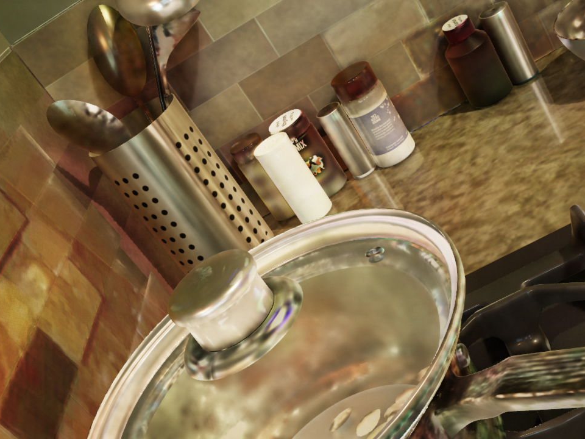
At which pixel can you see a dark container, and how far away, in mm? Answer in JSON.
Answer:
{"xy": [475, 55], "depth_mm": 765}

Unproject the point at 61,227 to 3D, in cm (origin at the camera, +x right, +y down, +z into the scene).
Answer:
(-20.1, 0.7, 69.8)

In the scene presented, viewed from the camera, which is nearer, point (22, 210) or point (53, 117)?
point (22, 210)

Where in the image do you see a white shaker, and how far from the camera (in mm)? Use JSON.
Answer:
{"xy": [281, 166], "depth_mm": 775}

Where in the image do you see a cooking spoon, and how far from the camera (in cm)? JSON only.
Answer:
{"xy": [107, 131], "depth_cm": 71.3}

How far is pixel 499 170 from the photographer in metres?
0.687

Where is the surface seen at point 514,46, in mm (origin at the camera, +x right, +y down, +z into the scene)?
(219, -171, 771)

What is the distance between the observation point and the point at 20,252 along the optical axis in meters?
0.622

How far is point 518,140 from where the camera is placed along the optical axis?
710 millimetres

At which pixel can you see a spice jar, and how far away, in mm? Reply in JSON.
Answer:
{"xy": [377, 116], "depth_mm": 780}

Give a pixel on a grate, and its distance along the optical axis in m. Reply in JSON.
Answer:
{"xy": [530, 289], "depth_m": 0.449}

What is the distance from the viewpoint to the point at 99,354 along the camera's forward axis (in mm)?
646

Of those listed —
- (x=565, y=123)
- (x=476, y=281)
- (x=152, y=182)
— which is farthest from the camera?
(x=152, y=182)

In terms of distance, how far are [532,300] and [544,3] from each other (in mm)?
444

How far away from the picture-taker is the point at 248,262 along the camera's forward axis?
0.327 metres

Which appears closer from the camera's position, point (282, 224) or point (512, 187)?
point (512, 187)

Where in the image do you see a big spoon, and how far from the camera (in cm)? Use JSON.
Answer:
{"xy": [129, 77], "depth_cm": 78.7}

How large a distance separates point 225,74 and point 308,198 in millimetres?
154

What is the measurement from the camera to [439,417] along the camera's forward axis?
305 mm

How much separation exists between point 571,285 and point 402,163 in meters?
0.384

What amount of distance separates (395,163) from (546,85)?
16.6cm

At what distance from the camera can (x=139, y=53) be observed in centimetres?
78.8

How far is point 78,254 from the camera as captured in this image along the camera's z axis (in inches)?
27.49
